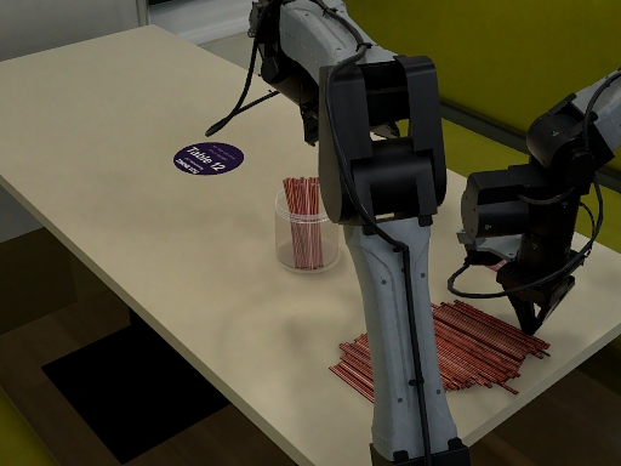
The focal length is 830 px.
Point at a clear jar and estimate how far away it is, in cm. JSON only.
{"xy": [308, 245], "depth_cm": 114.4}
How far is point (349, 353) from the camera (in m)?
1.01
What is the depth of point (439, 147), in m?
0.67
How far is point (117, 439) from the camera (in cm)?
186.6
